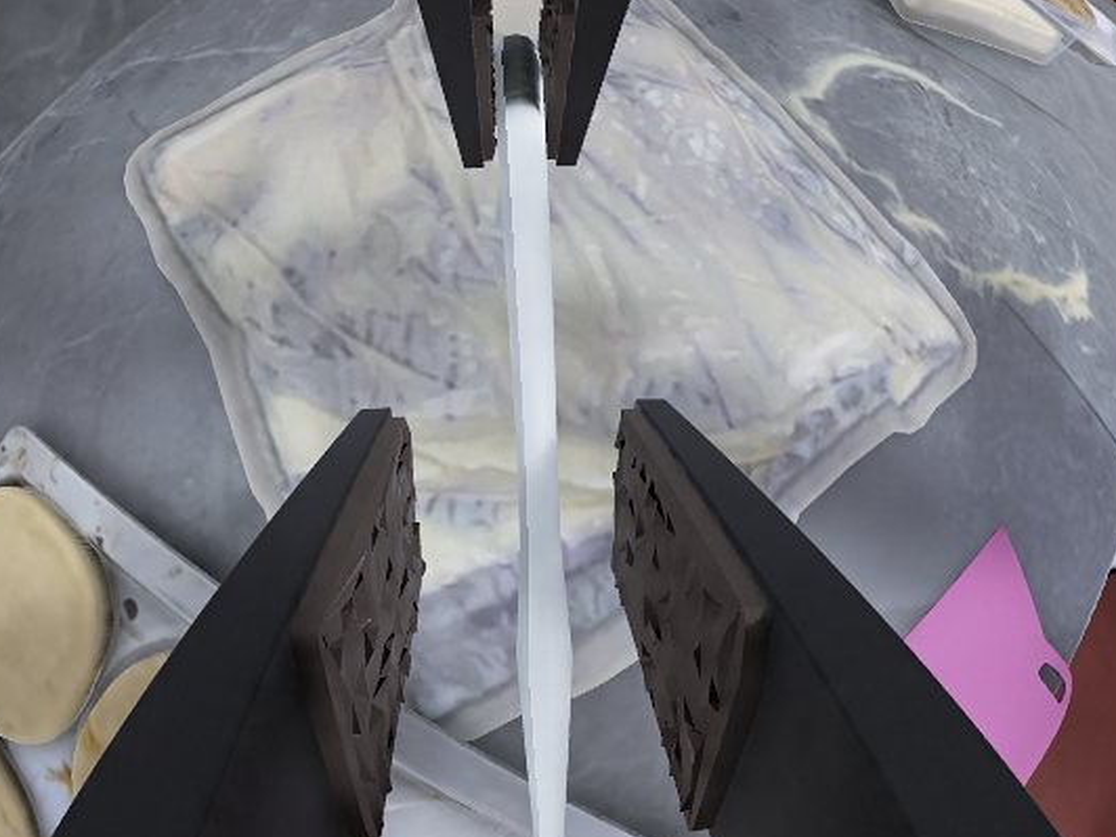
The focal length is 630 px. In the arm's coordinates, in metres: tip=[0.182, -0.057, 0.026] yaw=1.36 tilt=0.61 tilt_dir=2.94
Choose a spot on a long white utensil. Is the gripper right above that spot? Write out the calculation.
Long white utensil: at (512, 76)
Going straight down, the gripper lands at: (513, 561)
Gap right in the image ≈ 0.002 m
Gap up in the image ≈ 0.079 m
Image right, in the arm's axes = (cos(yaw), sin(yaw)) = (cos(1.36), sin(1.36)) = (0.209, 0.978)
Image up, in the arm's axes = (-sin(yaw), cos(yaw)) = (-0.978, 0.209)
Move = gap right × image right + gap up × image up = 0.002 × (0.209, 0.978) + 0.079 × (-0.978, 0.209) = (-0.077, 0.018) m
Target = tip + move = (0.182, -0.057) + (-0.077, 0.018) = (0.105, -0.039) m
Distance to move = √((-0.077)² + 0.018²) = 0.079 m
Lined up (within 0.02 m)? 0.079 ≥ 0.02, so no
